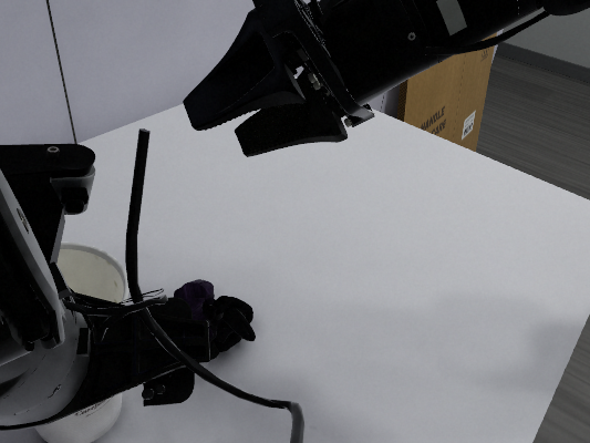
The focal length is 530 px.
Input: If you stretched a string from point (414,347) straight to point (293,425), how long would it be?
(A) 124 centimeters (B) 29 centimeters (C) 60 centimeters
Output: B
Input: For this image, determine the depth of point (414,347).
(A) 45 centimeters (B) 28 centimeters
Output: A
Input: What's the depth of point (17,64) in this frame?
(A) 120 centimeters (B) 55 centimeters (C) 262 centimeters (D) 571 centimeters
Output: B
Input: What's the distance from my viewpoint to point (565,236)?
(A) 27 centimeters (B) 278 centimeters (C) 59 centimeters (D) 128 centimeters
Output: C
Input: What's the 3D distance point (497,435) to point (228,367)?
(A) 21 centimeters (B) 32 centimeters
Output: A
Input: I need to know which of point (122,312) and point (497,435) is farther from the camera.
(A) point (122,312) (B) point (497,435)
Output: B
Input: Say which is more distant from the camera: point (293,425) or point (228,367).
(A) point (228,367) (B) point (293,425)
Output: A
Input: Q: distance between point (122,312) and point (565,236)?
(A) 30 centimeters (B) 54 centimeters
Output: B
